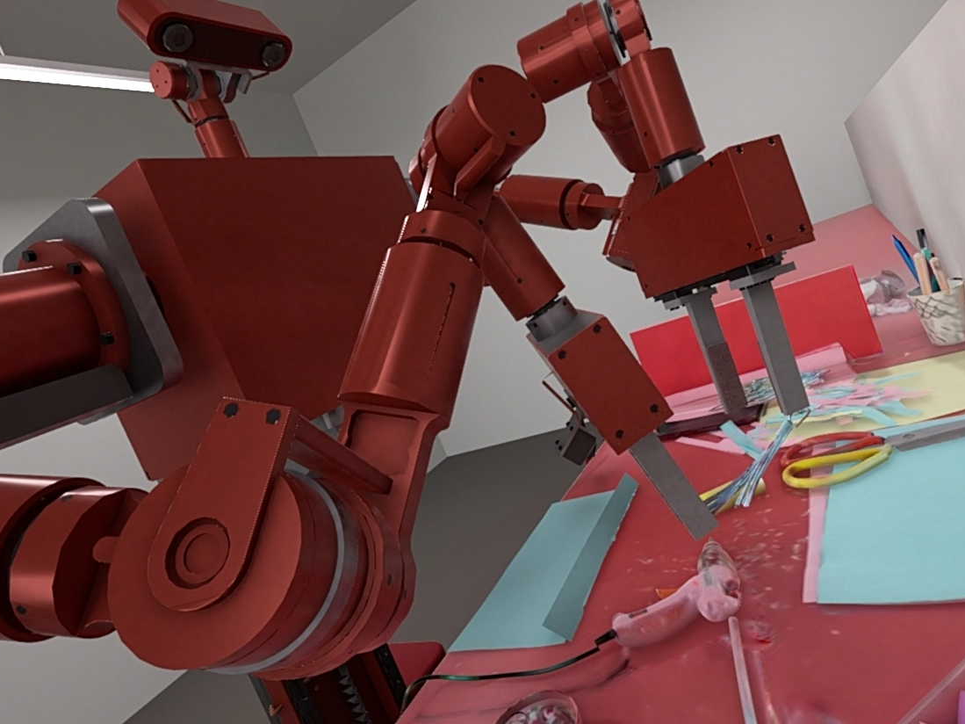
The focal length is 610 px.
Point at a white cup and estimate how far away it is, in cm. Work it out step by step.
Position in the image: (950, 317)
Edges: (937, 292), (951, 344)
Apparent size = sqrt((951 - 937)**2 + (344 - 292)**2) = 54 px
Physical size ~ 8.0 cm
Distance = focal length * physical size / apparent size = 610 * 8.0 / 54 = 90.4 cm
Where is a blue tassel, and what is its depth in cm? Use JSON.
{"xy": [762, 458], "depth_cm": 44.7}
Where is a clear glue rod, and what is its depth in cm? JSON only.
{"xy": [922, 706], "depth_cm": 35.1}
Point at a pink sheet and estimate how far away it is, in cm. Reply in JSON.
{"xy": [810, 578], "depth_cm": 50.1}
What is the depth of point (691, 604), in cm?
49.8
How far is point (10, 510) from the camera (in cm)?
24.1
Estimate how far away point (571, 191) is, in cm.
75.7
